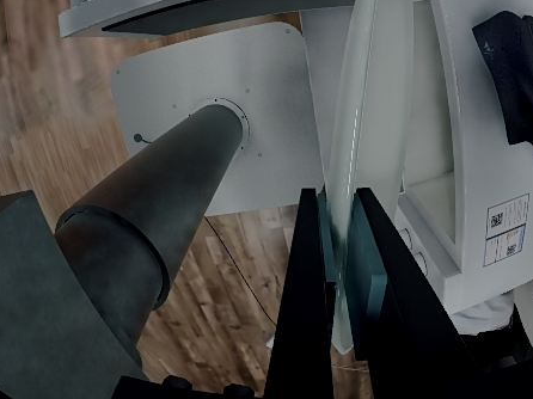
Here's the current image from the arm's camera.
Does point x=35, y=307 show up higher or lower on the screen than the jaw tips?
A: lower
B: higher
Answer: A
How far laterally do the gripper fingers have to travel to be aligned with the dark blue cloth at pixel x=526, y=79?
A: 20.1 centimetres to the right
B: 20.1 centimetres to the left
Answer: A
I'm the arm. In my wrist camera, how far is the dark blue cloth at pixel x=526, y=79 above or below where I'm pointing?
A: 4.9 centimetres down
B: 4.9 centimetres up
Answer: B
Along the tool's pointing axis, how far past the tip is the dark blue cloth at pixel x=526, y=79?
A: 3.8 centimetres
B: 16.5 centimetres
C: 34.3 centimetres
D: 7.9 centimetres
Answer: B
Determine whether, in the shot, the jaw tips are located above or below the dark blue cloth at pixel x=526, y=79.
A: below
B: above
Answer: A
